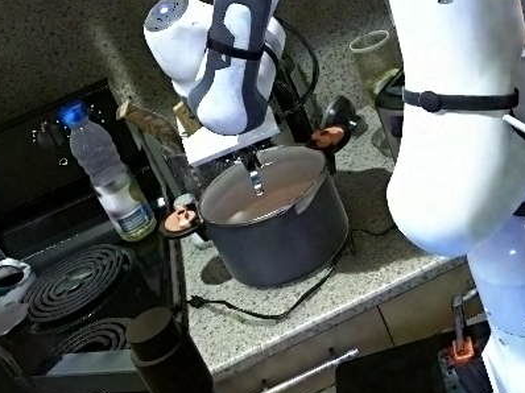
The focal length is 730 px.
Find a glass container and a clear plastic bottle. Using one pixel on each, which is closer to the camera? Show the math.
Glass container: at (370, 66), depth ≈ 155.6 cm
Clear plastic bottle: at (127, 223), depth ≈ 135.7 cm
Comparison: 135.7 < 155.6
Answer: clear plastic bottle
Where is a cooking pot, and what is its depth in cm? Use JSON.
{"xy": [326, 230], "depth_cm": 117.6}
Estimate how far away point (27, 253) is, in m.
1.452
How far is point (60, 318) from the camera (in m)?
1.217
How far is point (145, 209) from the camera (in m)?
1.378
